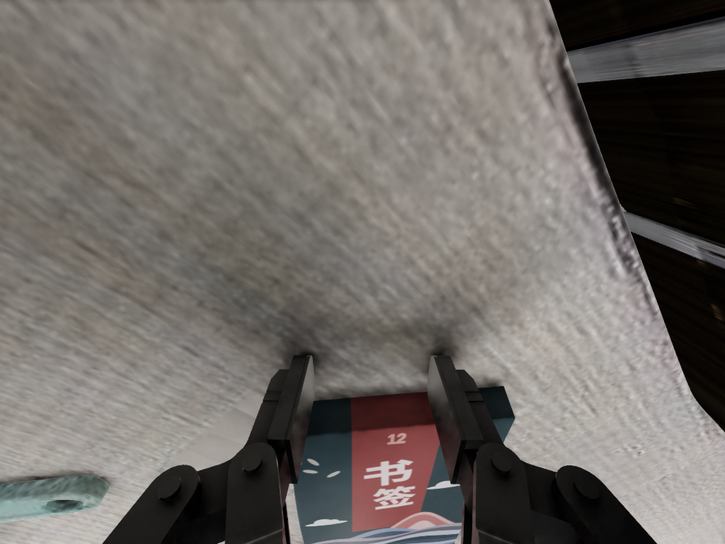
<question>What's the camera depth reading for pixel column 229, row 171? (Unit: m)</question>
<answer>Pixel column 229, row 171 sits about 0.081 meters away.</answer>
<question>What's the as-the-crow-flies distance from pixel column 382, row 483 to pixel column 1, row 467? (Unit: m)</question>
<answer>Estimated: 0.188 meters.</answer>
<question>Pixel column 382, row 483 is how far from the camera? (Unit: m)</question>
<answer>0.145 meters, roughly.</answer>
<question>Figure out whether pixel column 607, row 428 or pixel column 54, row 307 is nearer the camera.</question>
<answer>Pixel column 54, row 307 is closer.</answer>
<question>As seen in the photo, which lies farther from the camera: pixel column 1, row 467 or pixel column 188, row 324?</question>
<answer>That's pixel column 1, row 467.</answer>
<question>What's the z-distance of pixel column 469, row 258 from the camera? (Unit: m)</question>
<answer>About 0.101 meters from the camera.</answer>
